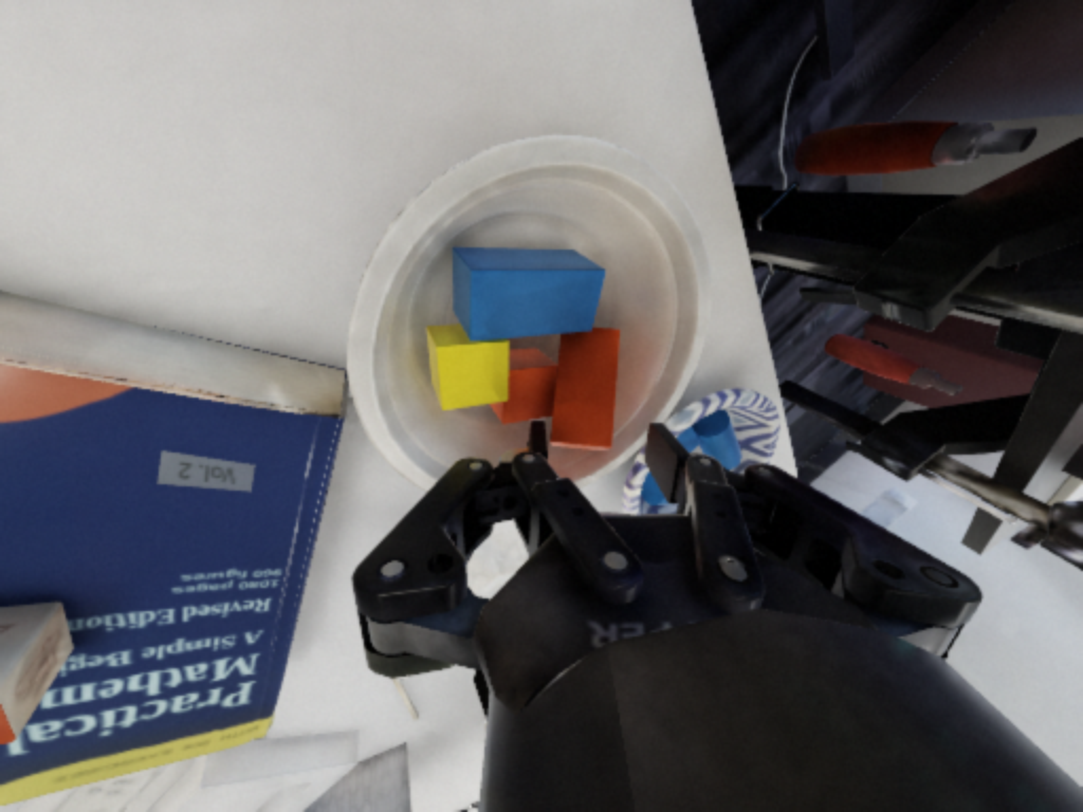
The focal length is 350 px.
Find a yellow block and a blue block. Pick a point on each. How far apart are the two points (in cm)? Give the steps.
Yellow block: at (462, 371), depth ≈ 14.9 cm
Blue block: at (531, 299), depth ≈ 14.7 cm
Difference across the image ≈ 4.2 cm
Depth difference = 14.9 - 14.7 = 0.2 cm
Distance = sqrt(difference across the image^2 + depth difference^2) = sqrt(4.2^2 + 0.2^2) = 4.2 cm
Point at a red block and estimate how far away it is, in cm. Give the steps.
Position in the image: (582, 385)
Edges: (580, 448), (589, 332)
Size in pixels = sqrt((589 - 580)^2 + (448 - 332)^2) = 116 px
Actual size ≈ 5.8 cm
Distance from the camera = focal length * actual size / size in pixels = 350 * 5.8 / 116 = 17.5 cm
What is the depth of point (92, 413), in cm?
10.7
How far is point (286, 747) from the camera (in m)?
0.303
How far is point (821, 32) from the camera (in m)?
0.854
